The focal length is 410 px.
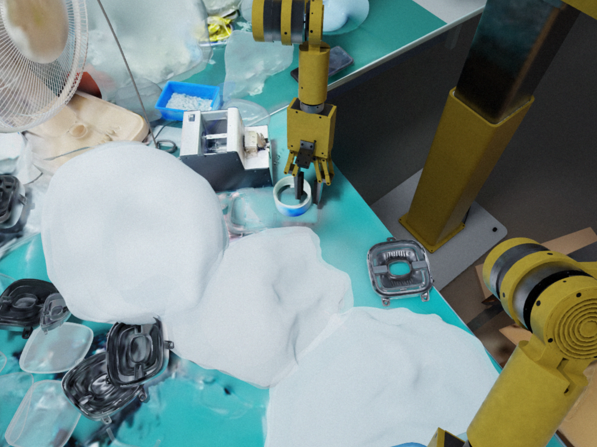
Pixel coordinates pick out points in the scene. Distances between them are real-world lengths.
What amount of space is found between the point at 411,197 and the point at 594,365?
1077 mm

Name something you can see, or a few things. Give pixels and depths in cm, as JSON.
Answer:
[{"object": "black housing", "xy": [5, 199], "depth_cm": 93.5}, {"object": "screw feeder machine", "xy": [237, 165], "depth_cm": 87.7}, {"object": "electric fan", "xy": [10, 6], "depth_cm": 66.1}]

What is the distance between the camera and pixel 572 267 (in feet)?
1.019

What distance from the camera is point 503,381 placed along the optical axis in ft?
1.035

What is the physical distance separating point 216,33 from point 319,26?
73.3cm

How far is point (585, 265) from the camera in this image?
329 mm

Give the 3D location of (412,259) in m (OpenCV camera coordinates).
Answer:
(0.237, 0.075, 0.846)

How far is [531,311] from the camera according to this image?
30.4 cm

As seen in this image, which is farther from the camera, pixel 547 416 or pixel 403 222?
pixel 403 222

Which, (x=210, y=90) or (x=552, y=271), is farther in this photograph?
(x=210, y=90)

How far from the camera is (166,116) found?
3.516 feet

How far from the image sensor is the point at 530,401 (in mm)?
295

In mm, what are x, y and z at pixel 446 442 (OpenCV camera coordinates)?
(129, 189, 353)

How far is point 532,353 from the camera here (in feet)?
0.996

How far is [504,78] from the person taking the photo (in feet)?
2.930

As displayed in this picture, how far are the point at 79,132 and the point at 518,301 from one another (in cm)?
101.5

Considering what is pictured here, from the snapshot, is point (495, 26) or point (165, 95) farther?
point (165, 95)

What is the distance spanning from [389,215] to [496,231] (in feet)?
1.407
